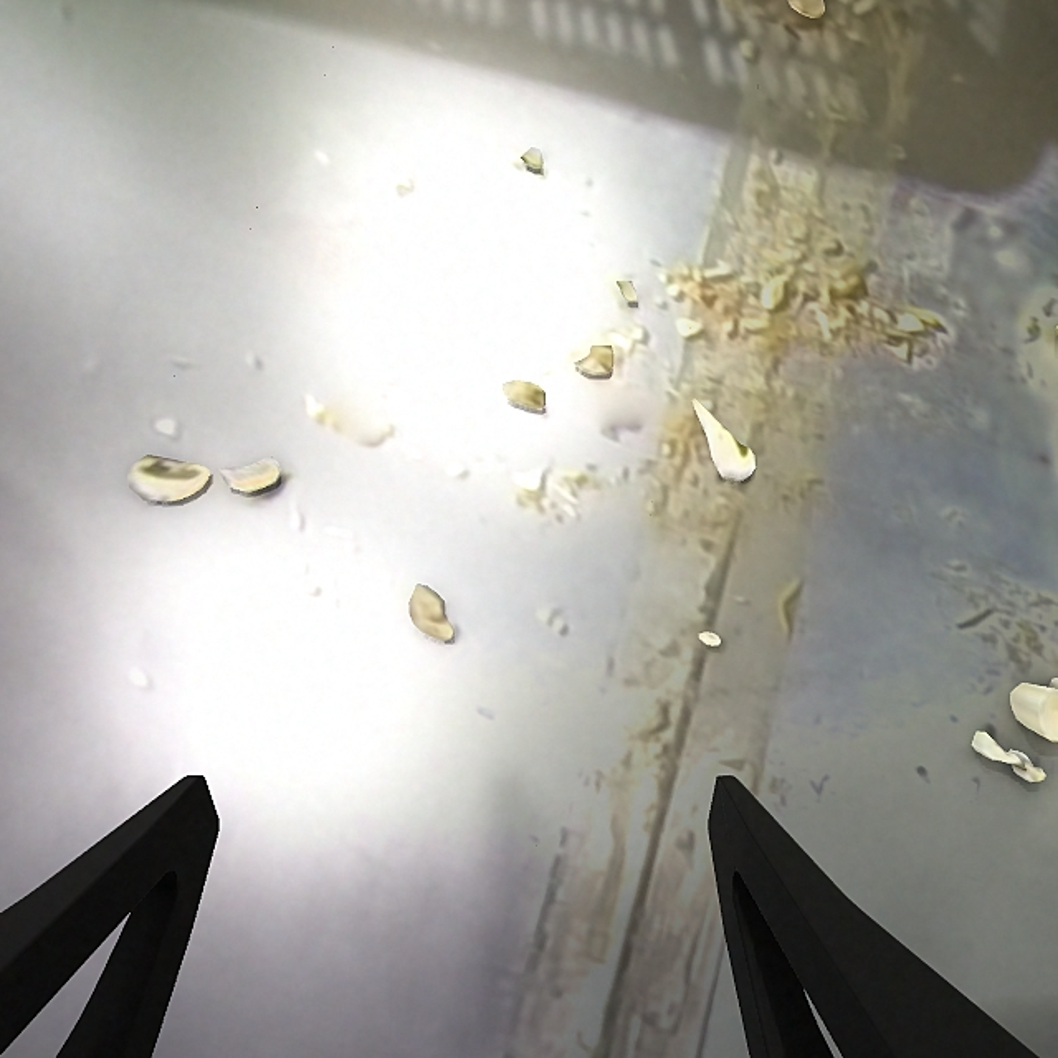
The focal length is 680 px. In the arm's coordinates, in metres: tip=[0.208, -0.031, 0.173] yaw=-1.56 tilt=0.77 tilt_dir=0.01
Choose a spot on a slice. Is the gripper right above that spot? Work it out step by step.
Slice: pixel (257, 473)
Spot straight below the gripper: (495, 752)
Error right in the image ≈ -0.094 m
Error up in the image ≈ 0.103 m
Image right, in the arm's axes = (cos(yaw), sin(yaw)) = (cos(-1.56), sin(-1.56)) = (0.011, -1.000)
Image up, in the arm's axes = (-sin(yaw), cos(yaw)) = (1.000, 0.011)
Move = error right · image right + error up · image up = -0.094 · (0.011, -1.000) + 0.103 · (1.000, 0.011) = (0.102, 0.095) m
Goal = tip + move = (0.208, -0.031) + (0.102, 0.095) = (0.310, 0.064) m
Distance to move = √(0.102² + 0.095²) = 0.139 m
Lined up (within 0.02 m)? 0.139 ≥ 0.02, so no
